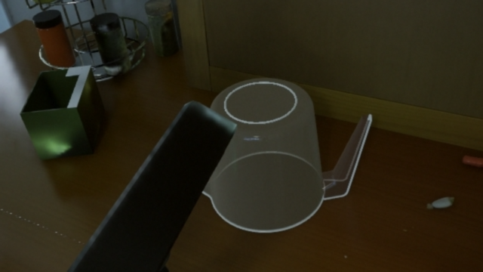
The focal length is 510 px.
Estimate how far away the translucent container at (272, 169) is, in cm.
53.0
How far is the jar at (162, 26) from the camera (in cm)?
83.6
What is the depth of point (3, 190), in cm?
62.5
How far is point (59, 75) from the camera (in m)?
0.70
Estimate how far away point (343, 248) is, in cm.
50.6
